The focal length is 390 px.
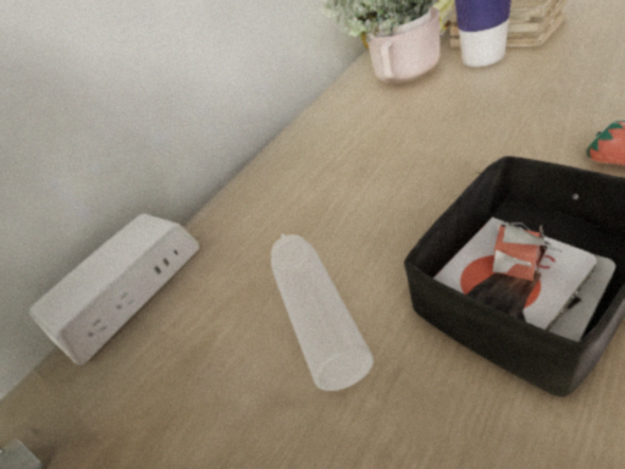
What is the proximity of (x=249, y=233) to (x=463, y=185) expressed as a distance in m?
0.27

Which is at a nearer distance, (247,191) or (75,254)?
(75,254)

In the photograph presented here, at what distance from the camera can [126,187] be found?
1.714 feet

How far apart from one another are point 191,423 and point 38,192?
31.4cm

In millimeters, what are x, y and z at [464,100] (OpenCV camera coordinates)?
(233, -205, 592)

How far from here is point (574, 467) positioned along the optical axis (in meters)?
0.24

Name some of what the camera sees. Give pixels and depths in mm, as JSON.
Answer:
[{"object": "clear squeeze bottle", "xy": [335, 368], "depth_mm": 304}, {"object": "white power outlet box", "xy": [121, 291], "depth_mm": 440}, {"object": "pink container", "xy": [422, 42], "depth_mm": 636}]

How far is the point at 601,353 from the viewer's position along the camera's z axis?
278 mm

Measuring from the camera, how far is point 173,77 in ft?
1.79

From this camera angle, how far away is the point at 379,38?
643 millimetres

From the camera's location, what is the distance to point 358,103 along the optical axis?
691 millimetres

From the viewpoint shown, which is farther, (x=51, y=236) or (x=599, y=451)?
(x=51, y=236)

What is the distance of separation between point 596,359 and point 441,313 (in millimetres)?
107

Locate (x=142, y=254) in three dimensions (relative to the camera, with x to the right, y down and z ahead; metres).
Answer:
(-0.198, 0.023, 0.450)

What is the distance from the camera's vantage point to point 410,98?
64.7 cm

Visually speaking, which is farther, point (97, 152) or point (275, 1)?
point (275, 1)

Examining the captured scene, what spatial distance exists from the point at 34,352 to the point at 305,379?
36.0 cm

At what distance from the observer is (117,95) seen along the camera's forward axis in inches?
19.29
